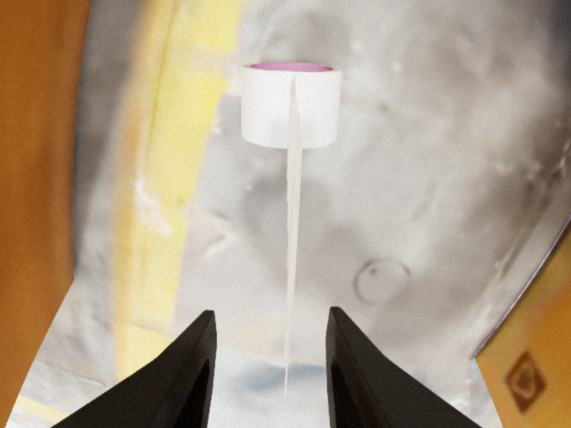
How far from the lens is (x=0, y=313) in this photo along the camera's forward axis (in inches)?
12.08

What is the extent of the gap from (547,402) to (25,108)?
76.6 centimetres

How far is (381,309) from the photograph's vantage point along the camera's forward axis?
0.58 meters

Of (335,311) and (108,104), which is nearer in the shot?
(335,311)

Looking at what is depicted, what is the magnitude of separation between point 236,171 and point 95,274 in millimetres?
302

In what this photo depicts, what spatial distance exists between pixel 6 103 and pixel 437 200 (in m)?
0.52

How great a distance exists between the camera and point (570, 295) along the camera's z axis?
1.499 feet

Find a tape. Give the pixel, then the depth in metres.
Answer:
(315,93), 0.337 metres

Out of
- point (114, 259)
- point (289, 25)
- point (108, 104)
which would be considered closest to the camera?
point (289, 25)

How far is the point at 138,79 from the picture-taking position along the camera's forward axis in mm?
420

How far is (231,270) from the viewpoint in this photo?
1.806 feet

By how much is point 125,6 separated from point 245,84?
0.20 m

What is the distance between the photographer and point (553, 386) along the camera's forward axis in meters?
0.43

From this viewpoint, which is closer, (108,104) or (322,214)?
(108,104)

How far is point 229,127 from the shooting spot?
1.480 ft

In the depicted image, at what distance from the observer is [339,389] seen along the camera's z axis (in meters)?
0.10

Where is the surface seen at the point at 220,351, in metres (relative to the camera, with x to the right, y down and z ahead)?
(-0.115, 0.244, 0.635)

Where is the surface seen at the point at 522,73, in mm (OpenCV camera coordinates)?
(309, -187, 406)
